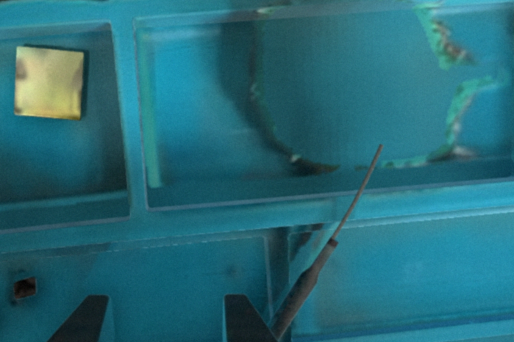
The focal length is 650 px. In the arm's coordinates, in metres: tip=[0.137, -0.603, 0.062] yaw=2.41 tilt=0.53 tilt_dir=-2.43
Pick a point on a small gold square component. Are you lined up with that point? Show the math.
Small gold square component: at (55, 90)
Going straight down, the gripper lands at: (165, 286)
Error right in the image ≈ -0.024 m
Error up in the image ≈ 0.044 m
Image right, in the arm's axes = (cos(yaw), sin(yaw)) = (cos(2.41), sin(2.41)) = (-0.744, 0.668)
Image up, in the arm's axes = (-sin(yaw), cos(yaw)) = (-0.668, -0.744)
Move = error right * image right + error up * image up = -0.024 * (-0.744, 0.668) + 0.044 * (-0.668, -0.744) = (-0.012, -0.049) m
Goal = tip + move = (0.137, -0.603) + (-0.012, -0.049) = (0.125, -0.652) m
Length of the move = sqrt((-0.012)^2 + (-0.049)^2) = 0.050 m
Lined up (within 0.02 m)? 0.050 >= 0.02, so no
